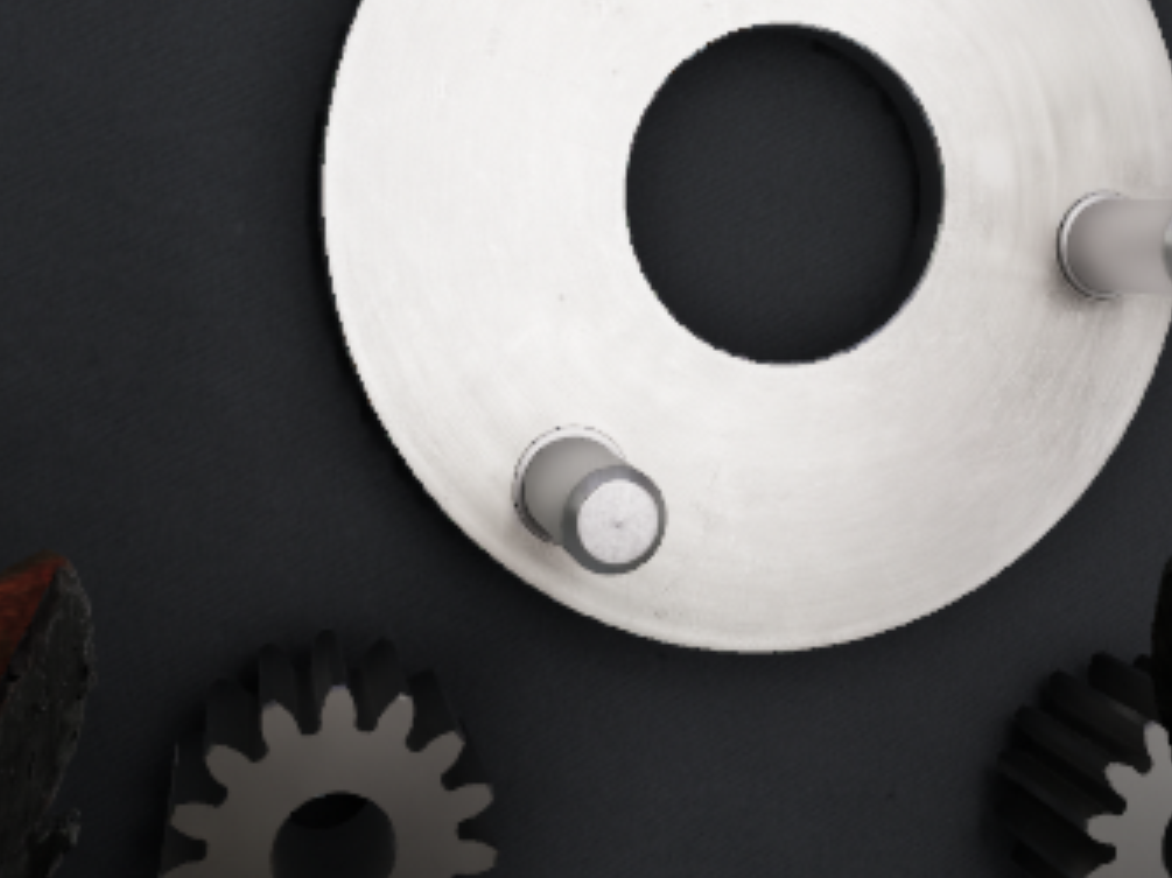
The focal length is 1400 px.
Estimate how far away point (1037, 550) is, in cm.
22.9
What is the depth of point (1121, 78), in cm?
22.2
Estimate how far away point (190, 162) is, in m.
0.196
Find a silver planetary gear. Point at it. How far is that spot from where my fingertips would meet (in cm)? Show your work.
Where the fingertips would meet: at (616, 664), depth ≈ 10.3 cm
Silver planetary gear: at (407, 736), depth ≈ 18.4 cm
Ahead = object depth - fingertip depth = 18.4 - 10.3 = 8.1 cm
Right of the fingertips ≈ -2.6 cm
Down from the fingertips ≈ 3.4 cm
Straight-line distance = √(ahead² + right² + down²) = √(8.1² + (-2.6)² + 3.4²) = 9.2 cm
